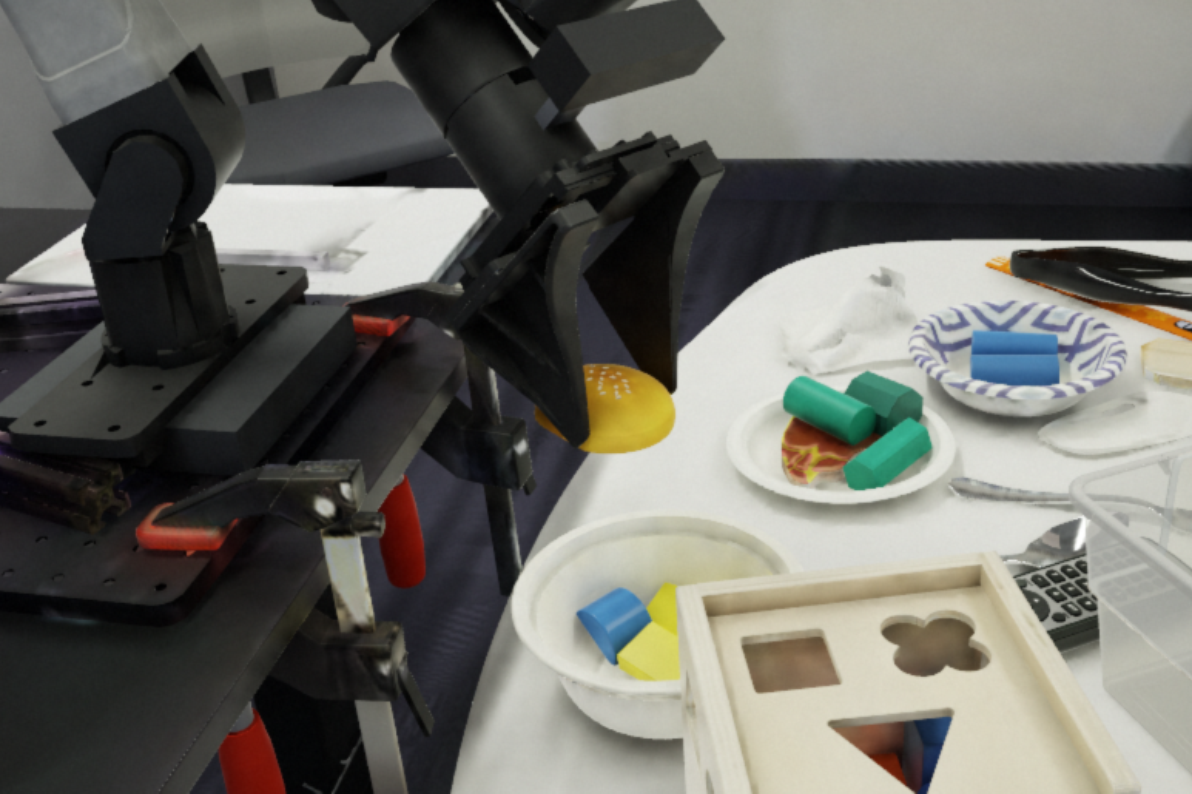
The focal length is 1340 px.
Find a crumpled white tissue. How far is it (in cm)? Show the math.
Pixel: (888, 321)
Opposite edges: (782, 331), (912, 310)
Span in the image = √((912 - 782)² + (331 - 310)²) = 132 px
Actual span ≈ 10.6 cm
Depth = focal length × actual span / span in the image = 1340 × 10.6 / 132 = 107.6 cm
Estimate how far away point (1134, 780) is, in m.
0.457
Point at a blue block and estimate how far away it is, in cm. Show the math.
Pixel: (628, 622)
Opposite edges: (593, 640), (644, 605)
Span in the image = √((644 - 593)² + (640 - 605)²) = 62 px
Actual span ≈ 3.4 cm
Depth = focal length × actual span / span in the image = 1340 × 3.4 / 62 = 73.5 cm
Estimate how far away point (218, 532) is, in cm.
59.5
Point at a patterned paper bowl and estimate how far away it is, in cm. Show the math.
Pixel: (1092, 358)
Opposite edges: (913, 358), (1126, 358)
Span in the image = 1126 - 913 = 213 px
Actual span ≈ 14.4 cm
Depth = focal length × actual span / span in the image = 1340 × 14.4 / 213 = 90.6 cm
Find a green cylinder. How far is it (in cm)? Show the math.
Pixel: (814, 398)
Opposite edges: (786, 389), (872, 431)
Span in the image = √((872 - 786)² + (431 - 389)²) = 96 px
Actual span ≈ 6.6 cm
Depth = focal length × actual span / span in the image = 1340 × 6.6 / 96 = 92.1 cm
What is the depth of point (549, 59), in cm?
54.7
